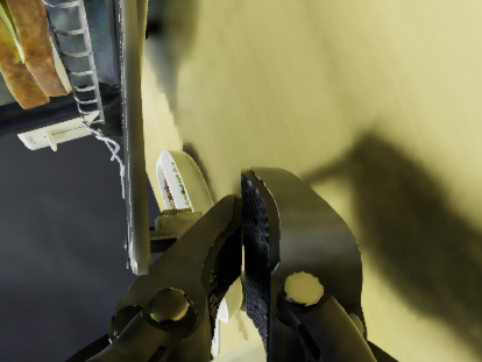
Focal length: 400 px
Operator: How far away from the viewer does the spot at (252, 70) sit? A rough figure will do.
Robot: Approximately 18 centimetres
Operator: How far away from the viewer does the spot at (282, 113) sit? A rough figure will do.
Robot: Approximately 17 centimetres
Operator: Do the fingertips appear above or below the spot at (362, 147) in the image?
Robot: Below
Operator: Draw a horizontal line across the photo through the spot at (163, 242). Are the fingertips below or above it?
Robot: Above
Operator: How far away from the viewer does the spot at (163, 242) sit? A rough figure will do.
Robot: Approximately 18 centimetres
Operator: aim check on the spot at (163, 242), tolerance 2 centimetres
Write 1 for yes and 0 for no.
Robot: 0
